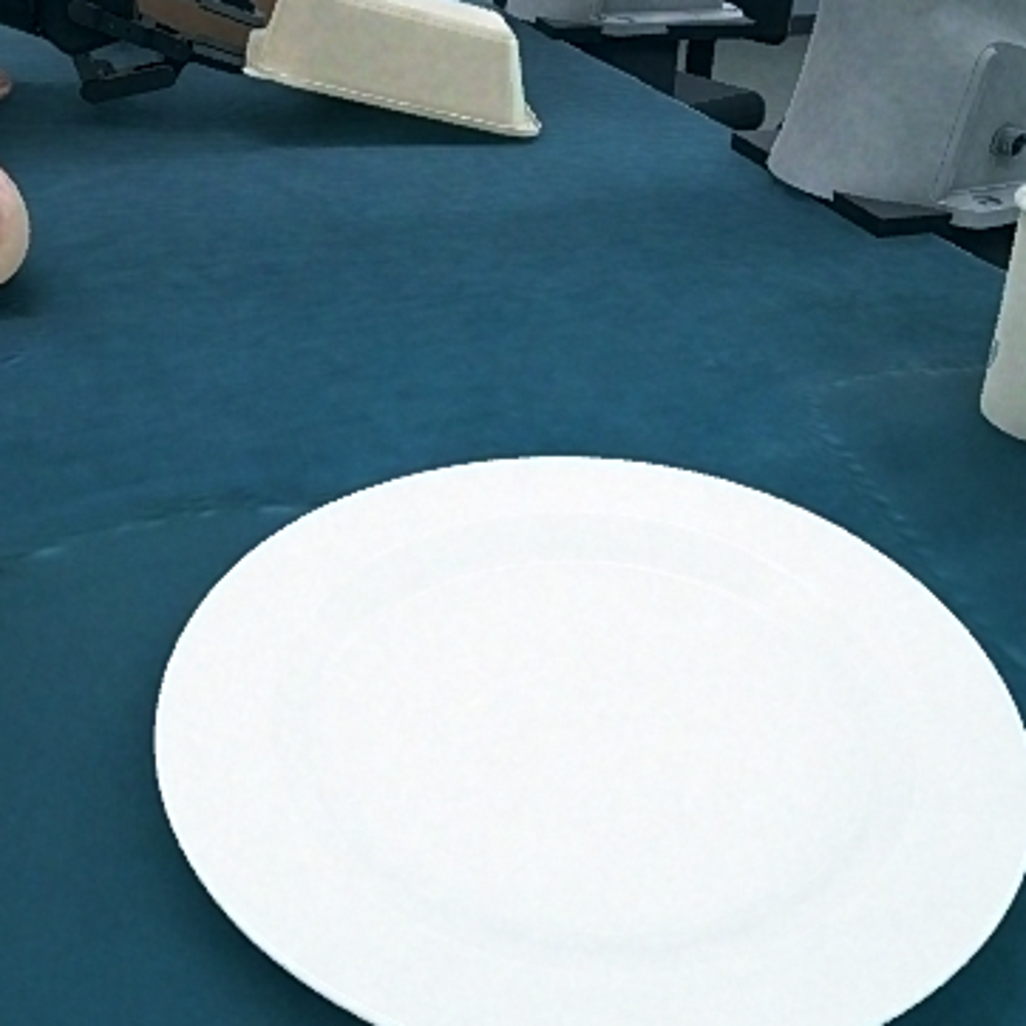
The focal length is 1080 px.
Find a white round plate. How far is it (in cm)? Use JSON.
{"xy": [590, 746], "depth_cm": 26.4}
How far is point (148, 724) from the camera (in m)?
0.270
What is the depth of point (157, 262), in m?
0.504
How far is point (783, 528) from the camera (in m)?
0.320
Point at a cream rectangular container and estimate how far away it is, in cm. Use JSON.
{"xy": [460, 83], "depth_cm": 66.9}
